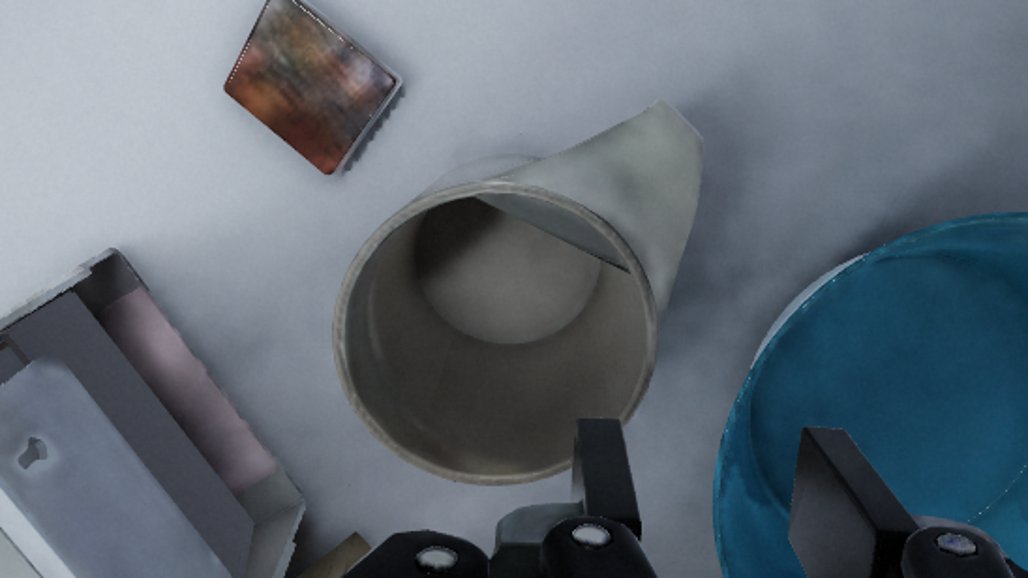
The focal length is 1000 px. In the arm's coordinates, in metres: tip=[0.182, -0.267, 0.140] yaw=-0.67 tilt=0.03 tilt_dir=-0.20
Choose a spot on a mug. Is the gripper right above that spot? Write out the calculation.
Mug: at (565, 319)
Going straight down, the gripper lands at: (602, 242)
Gap right in the picture ≈ -0.011 m
Gap up in the picture ≈ -0.029 m
Picture right, in the arm's axes = (cos(yaw), sin(yaw)) = (cos(-0.67), sin(-0.67)) = (0.784, -0.621)
Picture up, in the arm's axes = (-sin(yaw), cos(yaw)) = (0.621, 0.784)
Move = gap right × picture right + gap up × picture up = -0.011 × (0.784, -0.621) + (-0.029) × (0.621, 0.784) = (-0.027, -0.016) m
Target = tip + move = (0.182, -0.267) + (-0.027, -0.016) = (0.155, -0.283) m
Distance to move = √((-0.027)² + (-0.016)²) = 0.031 m
Lined up (within 0.02 m)? 0.031 ≥ 0.02, so no
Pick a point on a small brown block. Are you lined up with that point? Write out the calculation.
Small brown block: at (332, 87)
Going straight down, the gripper lands at: (602, 242)
Gap right in the picture ≈ -0.091 m
Gap up in the picture ≈ 0.049 m
Picture right, in the arm's axes = (cos(yaw), sin(yaw)) = (cos(-0.67), sin(-0.67)) = (0.784, -0.621)
Picture up, in the arm's axes = (-sin(yaw), cos(yaw)) = (0.621, 0.784)
Move = gap right × picture right + gap up × picture up = -0.091 × (0.784, -0.621) + 0.049 × (0.621, 0.784) = (-0.041, 0.095) m
Target = tip + move = (0.182, -0.267) + (-0.041, 0.095) = (0.141, -0.172) m
Distance to move = √((-0.041)² + 0.095²) = 0.103 m
Lined up (within 0.02 m)? 0.103 ≥ 0.02, so no
